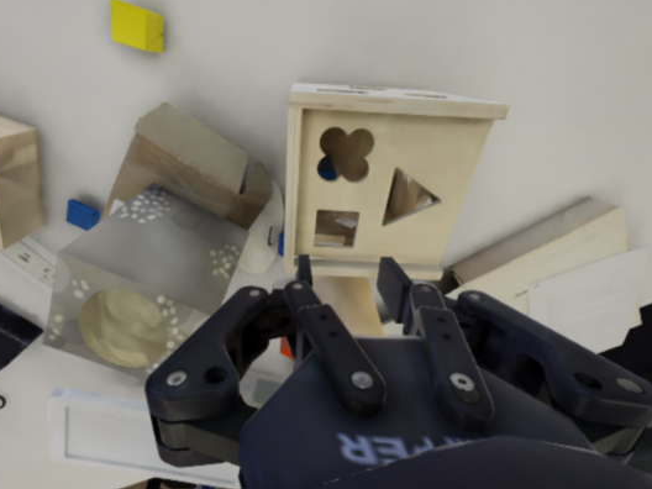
[request] what depth is the point at (437,331) at
A) 27.2 cm B) 9.4 cm C) 16.0 cm D) 5.5 cm
[reply] B
[request] the camera and the grey box seen at (119,315) more than 40 cm apart?
A) Yes B) No
[reply] B
[request] Which of these is closer to the viewer: the cream book seen at (590,235) or the brown cardboard box seen at (150,157)?
A) the cream book B) the brown cardboard box
[reply] B
[request] Looking at this photo, what's the depth of the wooden toy box seen at (383,193)?
A) 45.6 cm B) 5.3 cm C) 22.3 cm D) 10.9 cm
[reply] C
[request] What's the depth to the point at (14,364)?
A) 72.9 cm B) 47.2 cm
[reply] B
